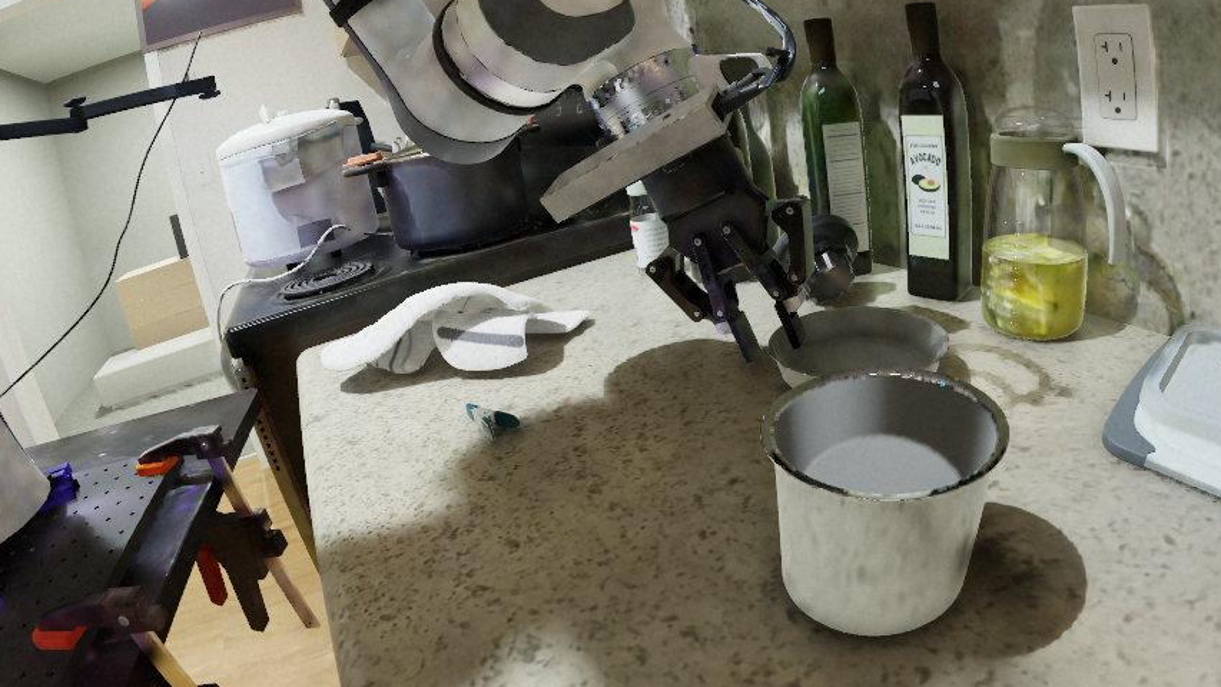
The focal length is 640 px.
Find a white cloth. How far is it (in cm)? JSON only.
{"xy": [497, 339], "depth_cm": 55.5}
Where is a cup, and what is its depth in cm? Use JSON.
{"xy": [871, 460], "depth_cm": 28.4}
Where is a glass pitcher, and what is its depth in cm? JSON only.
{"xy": [1031, 259], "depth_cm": 39.4}
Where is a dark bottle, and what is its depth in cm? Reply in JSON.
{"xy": [935, 106], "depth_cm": 46.5}
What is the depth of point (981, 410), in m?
0.227
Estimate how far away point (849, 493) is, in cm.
19.7
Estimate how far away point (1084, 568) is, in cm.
21.0
